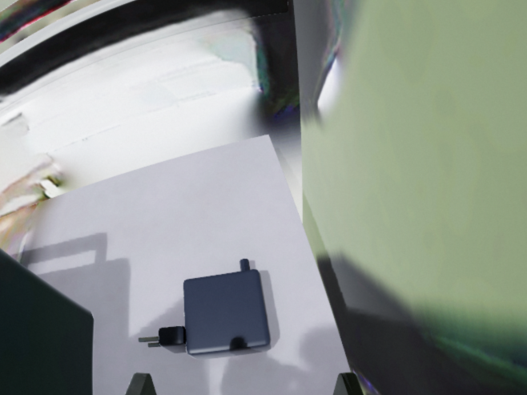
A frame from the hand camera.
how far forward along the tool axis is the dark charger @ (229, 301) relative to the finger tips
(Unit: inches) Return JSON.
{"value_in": 3.8}

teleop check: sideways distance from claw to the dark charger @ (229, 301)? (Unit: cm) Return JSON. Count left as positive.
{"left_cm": 1.3}

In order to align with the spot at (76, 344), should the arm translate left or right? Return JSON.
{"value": "left"}

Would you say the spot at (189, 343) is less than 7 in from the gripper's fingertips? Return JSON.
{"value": true}

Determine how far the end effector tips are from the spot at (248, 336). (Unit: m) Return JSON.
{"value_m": 0.085}

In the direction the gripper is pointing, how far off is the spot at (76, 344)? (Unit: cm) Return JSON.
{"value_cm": 7.0}

